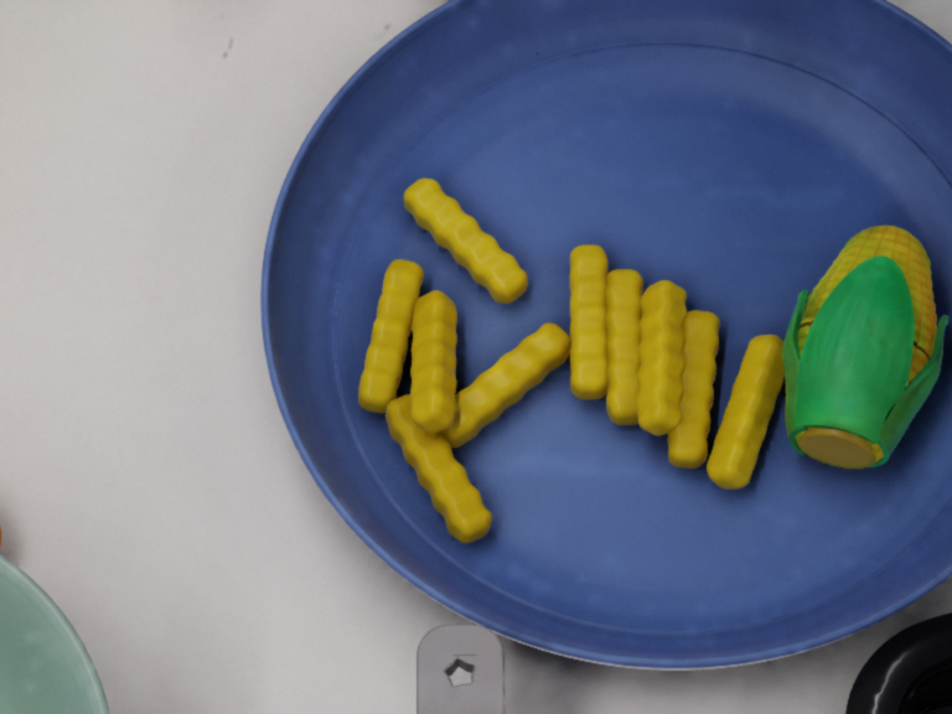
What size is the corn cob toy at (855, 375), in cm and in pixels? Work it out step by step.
True size ≈ 7.7 cm
Opposite edges: (829, 464), (900, 228)
Size in the image = sqrt((900 - 829)^2 + (464 - 228)^2) = 246 px
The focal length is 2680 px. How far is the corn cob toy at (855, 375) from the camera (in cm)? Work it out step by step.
Distance from the camera = focal length * true size / size in the image = 2680 * 7.7 / 246 = 83.9 cm
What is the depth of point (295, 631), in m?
0.816
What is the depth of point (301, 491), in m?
0.837
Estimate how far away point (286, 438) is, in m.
0.846
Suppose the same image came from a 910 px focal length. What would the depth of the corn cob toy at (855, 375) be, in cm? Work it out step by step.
Distance from the camera = focal length * true size / size in the image = 910 * 7.7 / 246 = 28.5 cm
